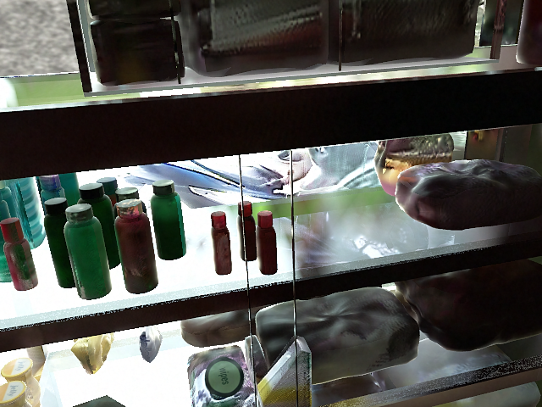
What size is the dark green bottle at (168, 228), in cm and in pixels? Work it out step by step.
Physical span ≈ 10.3 cm
Edge pixels: (162, 179), (172, 260)
Span in pixels = √((172 - 162)² + (260 - 179)²) = 82 px
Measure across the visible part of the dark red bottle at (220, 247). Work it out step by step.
Physical span ≈ 7.7 cm
Edge pixels: (217, 211), (224, 275)
Span in pixels = √((224 - 217)² + (275 - 211)²) = 64 px
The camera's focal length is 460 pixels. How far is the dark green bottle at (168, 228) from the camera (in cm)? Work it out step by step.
Depth = focal length × physical span / span in pixels = 460 × 10.3 / 82 = 57.8 cm
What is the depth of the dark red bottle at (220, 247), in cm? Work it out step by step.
Depth = focal length × physical span / span in pixels = 460 × 7.7 / 64 = 55.3 cm
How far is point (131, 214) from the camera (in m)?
0.490
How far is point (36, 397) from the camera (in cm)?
64.6
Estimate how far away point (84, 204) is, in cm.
49.8
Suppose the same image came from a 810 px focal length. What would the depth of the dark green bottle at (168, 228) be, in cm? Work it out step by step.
Depth = focal length × physical span / span in pixels = 810 × 10.3 / 82 = 101.7 cm
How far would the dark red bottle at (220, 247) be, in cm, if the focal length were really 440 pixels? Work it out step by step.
Depth = focal length × physical span / span in pixels = 440 × 7.7 / 64 = 52.9 cm
